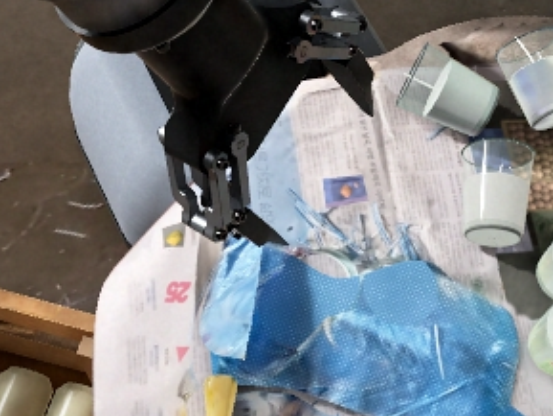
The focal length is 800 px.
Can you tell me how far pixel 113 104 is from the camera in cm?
124.7

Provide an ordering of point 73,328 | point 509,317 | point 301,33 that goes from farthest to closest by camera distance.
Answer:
point 73,328
point 509,317
point 301,33

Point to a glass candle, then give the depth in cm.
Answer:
(485,213), 70.1 cm

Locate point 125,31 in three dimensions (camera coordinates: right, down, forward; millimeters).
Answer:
(-53, -62, 290)

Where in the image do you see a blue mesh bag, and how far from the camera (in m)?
[360, 317], 0.699 m

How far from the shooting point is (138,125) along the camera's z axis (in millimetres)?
1222

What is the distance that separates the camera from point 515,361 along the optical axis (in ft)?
2.29

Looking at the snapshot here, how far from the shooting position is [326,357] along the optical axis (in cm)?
67.9

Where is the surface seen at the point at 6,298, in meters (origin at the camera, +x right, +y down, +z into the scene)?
(-0.354, 0.119, 1.096)

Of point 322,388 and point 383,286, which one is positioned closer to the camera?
point 322,388

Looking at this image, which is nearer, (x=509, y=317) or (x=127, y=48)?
(x=127, y=48)

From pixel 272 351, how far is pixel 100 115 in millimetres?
700

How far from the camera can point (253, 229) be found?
0.41 metres

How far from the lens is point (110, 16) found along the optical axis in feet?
0.94

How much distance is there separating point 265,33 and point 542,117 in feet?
1.64

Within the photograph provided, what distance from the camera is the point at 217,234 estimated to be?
1.278ft

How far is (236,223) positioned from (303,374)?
30.6 centimetres

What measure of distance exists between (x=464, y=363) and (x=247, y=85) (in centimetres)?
41.7

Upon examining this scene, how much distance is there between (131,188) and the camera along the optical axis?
1.24 m
